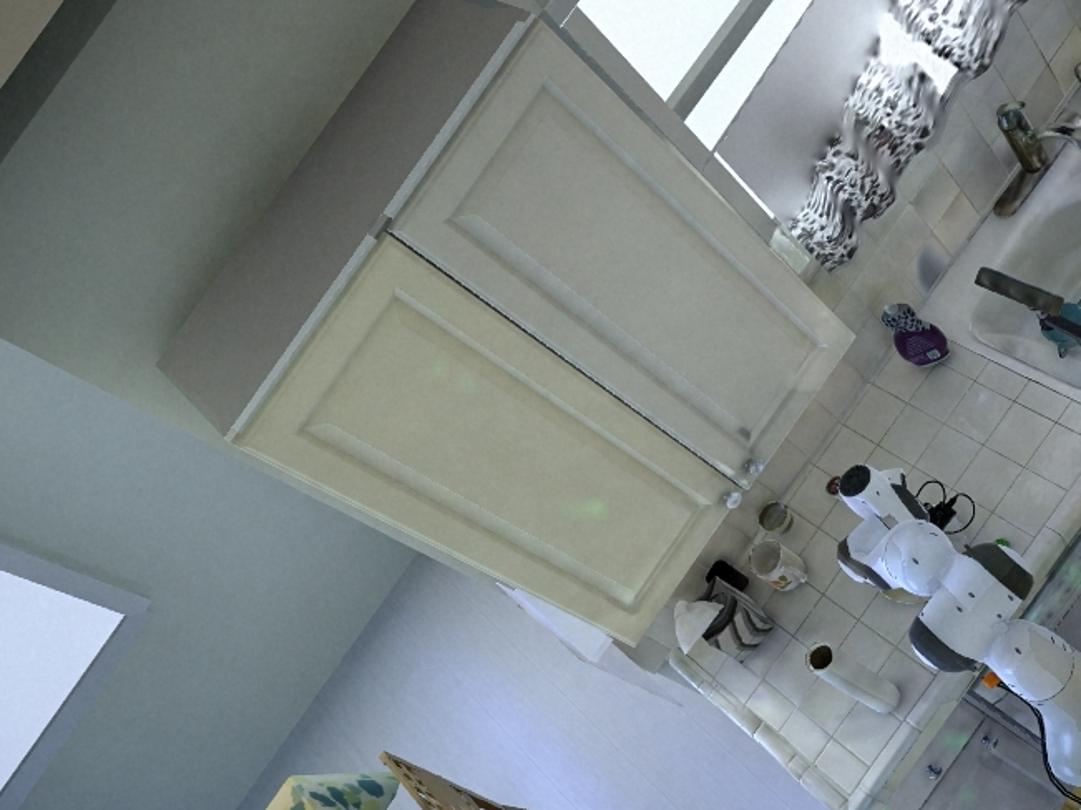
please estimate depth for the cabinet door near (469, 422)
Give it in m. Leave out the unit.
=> 1.99
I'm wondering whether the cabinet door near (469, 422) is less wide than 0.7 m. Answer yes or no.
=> yes
